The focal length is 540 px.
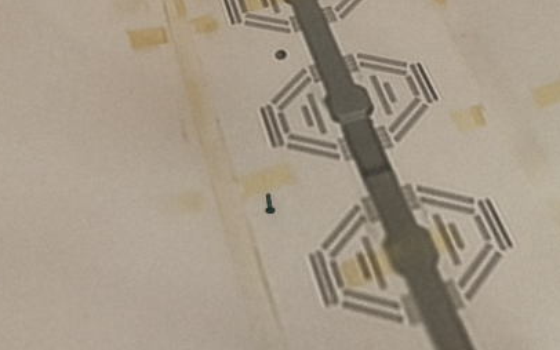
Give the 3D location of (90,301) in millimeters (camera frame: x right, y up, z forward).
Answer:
(-80, -53, 229)

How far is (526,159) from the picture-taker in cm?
26.5

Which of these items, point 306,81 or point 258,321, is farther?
point 306,81

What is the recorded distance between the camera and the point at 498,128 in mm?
273

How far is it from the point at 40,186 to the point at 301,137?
0.126 m

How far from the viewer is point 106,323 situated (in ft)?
0.743

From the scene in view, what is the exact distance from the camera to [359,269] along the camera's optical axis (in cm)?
24.7

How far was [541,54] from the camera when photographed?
283mm

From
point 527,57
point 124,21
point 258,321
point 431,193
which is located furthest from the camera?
point 124,21

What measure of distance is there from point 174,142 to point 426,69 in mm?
140

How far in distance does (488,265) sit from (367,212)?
5.9 centimetres

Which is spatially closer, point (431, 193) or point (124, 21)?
point (431, 193)

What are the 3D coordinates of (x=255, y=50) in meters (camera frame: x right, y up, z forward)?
(-0.013, 0.070, 0.302)

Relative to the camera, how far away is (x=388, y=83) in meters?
0.288

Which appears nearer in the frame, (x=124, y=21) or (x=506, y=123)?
(x=506, y=123)

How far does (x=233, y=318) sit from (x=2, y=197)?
0.381 ft

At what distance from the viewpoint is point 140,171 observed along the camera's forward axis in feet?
0.865

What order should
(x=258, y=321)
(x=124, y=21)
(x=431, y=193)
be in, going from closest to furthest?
(x=258, y=321) < (x=431, y=193) < (x=124, y=21)

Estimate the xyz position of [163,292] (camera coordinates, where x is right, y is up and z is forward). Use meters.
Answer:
(-0.051, -0.052, 0.238)

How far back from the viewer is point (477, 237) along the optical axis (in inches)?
9.83

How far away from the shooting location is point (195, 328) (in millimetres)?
233

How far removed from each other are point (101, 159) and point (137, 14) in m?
0.098

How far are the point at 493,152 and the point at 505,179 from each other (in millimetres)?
16
